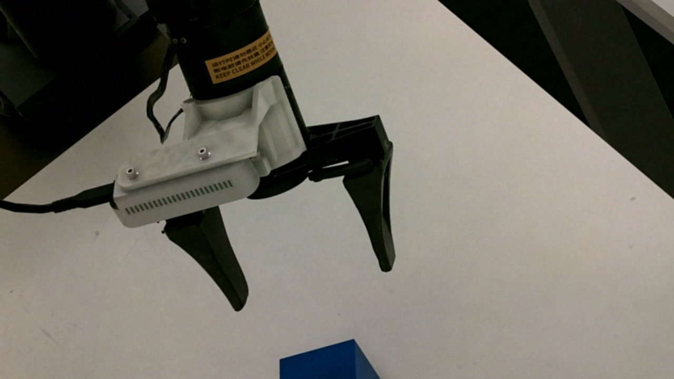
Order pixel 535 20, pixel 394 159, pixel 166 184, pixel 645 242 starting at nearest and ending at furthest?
pixel 166 184 < pixel 645 242 < pixel 394 159 < pixel 535 20

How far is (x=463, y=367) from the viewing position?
1.64 metres

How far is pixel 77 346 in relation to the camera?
178.3 cm

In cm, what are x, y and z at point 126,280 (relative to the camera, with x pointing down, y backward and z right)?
(6.2, -180.3, -14.2)

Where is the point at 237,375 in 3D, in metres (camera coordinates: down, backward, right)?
(0.119, -1.710, -0.064)

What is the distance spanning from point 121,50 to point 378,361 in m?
0.43

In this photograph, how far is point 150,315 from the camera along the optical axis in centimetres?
177.4

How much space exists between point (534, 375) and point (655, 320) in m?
0.08

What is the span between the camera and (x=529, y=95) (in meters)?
1.77

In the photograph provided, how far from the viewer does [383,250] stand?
1590 millimetres

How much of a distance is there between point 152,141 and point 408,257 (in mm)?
253

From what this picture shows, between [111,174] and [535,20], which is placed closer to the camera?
[111,174]

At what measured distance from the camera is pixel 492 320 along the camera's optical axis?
165.6 cm

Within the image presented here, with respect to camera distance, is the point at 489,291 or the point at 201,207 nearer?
the point at 201,207

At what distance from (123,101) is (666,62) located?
3.142ft

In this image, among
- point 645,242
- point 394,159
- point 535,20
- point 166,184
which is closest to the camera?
point 166,184

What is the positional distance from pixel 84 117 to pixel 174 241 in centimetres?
38.2

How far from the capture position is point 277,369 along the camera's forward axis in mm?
1700

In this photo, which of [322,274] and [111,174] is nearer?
[322,274]

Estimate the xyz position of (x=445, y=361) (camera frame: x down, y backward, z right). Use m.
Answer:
(0.106, -1.650, 0.067)

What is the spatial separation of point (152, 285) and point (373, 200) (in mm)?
271

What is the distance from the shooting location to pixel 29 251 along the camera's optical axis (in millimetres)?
1859

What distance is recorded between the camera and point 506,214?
1707 millimetres
